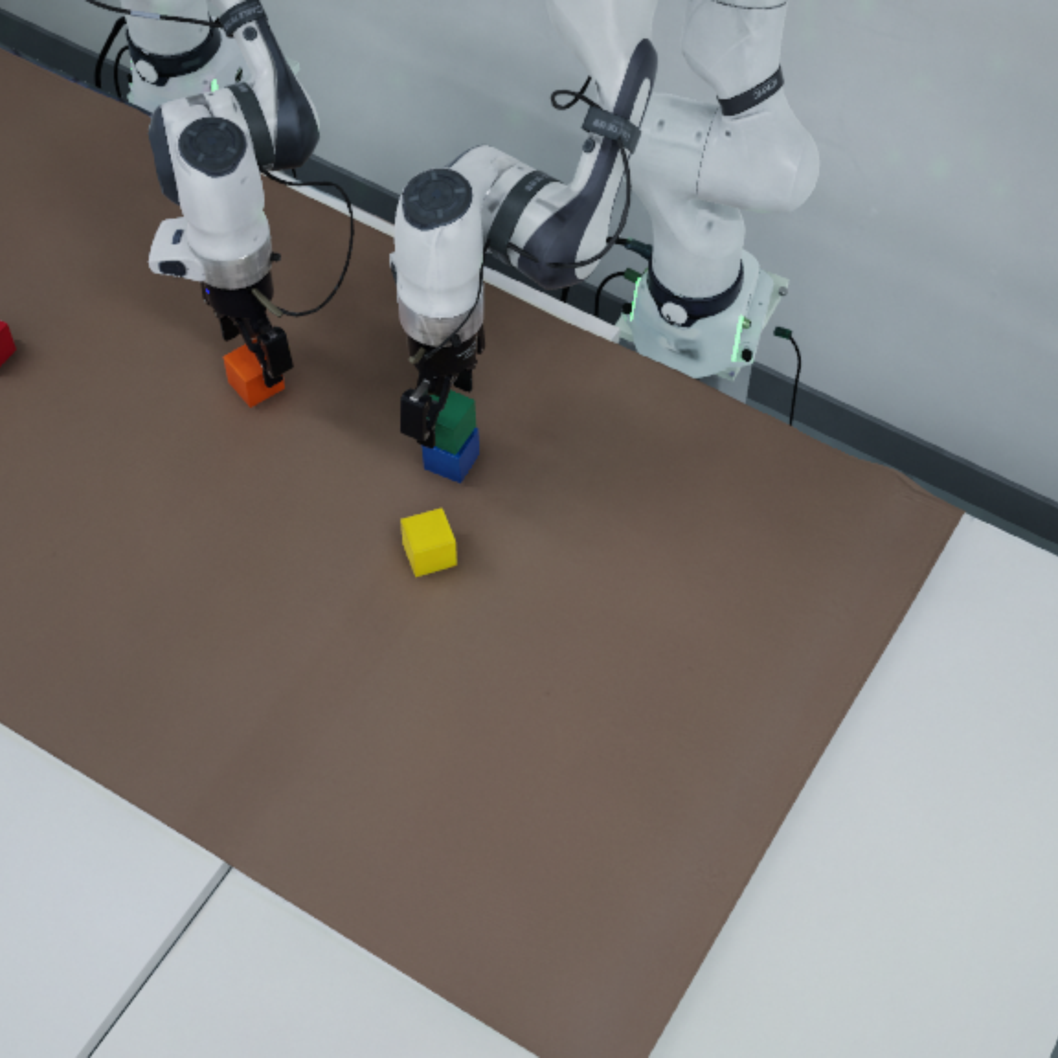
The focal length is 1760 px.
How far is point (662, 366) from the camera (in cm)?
214.5
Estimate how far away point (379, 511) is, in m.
2.014
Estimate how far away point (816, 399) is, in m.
2.991
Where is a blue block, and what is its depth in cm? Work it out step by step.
Position in the image: (445, 469)
Edges: (424, 468), (478, 451)
Size in the image = sqrt((478 - 424)^2 + (468 - 451)^2) = 57 px
Actual size ≈ 6.6 cm
Distance from the camera = focal length * actual size / size in the image = 1760 * 6.6 / 57 = 203.8 cm
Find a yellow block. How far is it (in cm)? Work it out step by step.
Position in the image: (430, 533)
Edges: (420, 514), (437, 570)
Size in the image = sqrt((437 - 420)^2 + (570 - 514)^2) = 59 px
Actual size ≈ 6.6 cm
Distance from the camera = focal length * actual size / size in the image = 1760 * 6.6 / 59 = 196.9 cm
